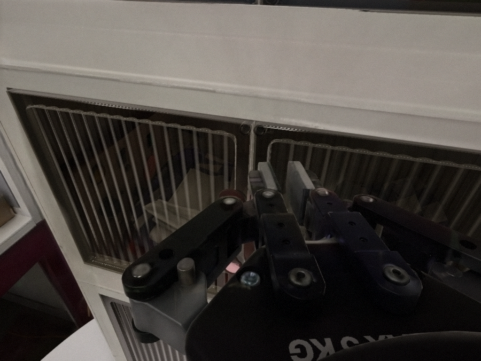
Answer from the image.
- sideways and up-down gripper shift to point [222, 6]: Left: 1.2 inches, up: 3.6 inches
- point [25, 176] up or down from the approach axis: Down
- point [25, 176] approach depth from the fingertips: 4.3 inches
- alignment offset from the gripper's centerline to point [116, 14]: Left: 3.6 inches, up: 3.5 inches
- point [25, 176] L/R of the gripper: Left
